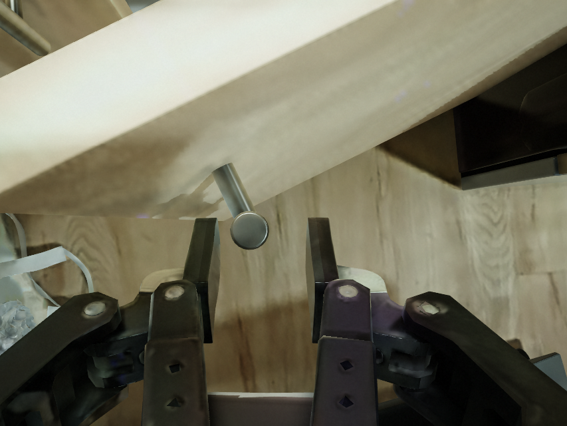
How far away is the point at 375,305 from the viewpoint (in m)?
0.136

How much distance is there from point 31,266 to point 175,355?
68.8cm

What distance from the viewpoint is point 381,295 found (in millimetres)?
139

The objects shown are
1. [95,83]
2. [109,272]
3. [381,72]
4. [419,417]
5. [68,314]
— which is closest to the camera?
[95,83]

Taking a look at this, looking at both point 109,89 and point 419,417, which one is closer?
point 109,89

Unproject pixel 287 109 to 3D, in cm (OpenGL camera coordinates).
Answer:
(0.1, 2.9, -14.7)

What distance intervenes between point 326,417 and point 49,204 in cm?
7.6

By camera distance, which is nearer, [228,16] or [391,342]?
[228,16]

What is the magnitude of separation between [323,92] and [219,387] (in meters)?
0.752

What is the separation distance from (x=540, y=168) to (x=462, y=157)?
220 millimetres

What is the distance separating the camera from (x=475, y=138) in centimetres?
76.5

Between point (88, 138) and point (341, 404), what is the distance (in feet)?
0.220

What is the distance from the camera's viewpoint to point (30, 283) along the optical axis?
0.815m

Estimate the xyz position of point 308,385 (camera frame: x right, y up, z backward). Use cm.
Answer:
(3.9, -27.0, -83.1)

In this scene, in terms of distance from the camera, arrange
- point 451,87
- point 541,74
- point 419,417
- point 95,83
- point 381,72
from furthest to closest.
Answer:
point 419,417 > point 541,74 > point 451,87 > point 381,72 > point 95,83

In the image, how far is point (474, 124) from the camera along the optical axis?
765 mm

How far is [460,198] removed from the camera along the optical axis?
0.846 meters

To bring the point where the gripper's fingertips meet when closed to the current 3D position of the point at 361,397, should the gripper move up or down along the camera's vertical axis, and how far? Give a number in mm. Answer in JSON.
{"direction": "down", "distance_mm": 24}

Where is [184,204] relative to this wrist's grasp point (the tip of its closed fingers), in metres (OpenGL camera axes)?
(-0.042, 0.014, -0.085)

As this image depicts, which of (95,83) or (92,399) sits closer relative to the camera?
(95,83)

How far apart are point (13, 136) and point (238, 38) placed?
4.4 cm

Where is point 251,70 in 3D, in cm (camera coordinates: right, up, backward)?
(-0.6, 2.6, -9.5)

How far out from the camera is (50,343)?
0.371 ft

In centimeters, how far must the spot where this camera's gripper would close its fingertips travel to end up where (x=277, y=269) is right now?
66.0

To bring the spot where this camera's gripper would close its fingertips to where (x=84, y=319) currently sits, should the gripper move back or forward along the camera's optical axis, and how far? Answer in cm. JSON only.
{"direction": "back", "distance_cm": 5.6}

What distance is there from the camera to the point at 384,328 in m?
0.128

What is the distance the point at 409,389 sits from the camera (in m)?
0.133
